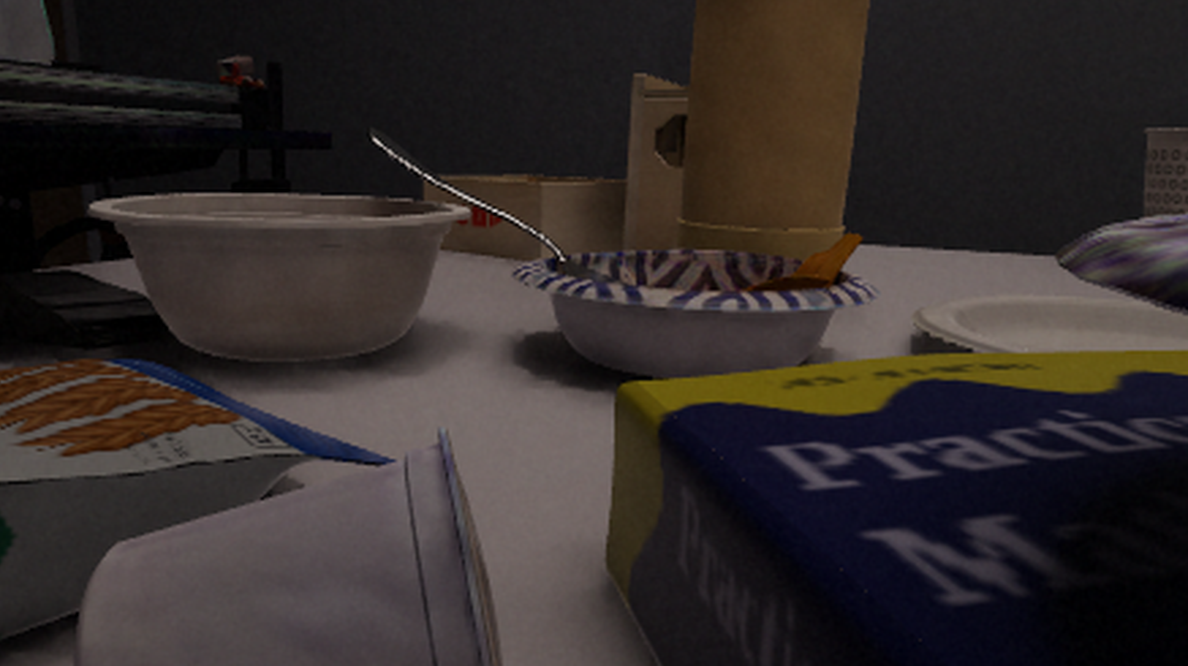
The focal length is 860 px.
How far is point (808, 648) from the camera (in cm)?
9.5
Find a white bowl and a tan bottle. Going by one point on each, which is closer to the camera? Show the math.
White bowl: pixel (226, 303), depth ≈ 32.1 cm
Tan bottle: pixel (762, 23), depth ≈ 42.6 cm
Depths: 32.1 < 42.6
Closer: white bowl
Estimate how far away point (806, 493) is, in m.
0.12
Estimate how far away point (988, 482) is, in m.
0.12
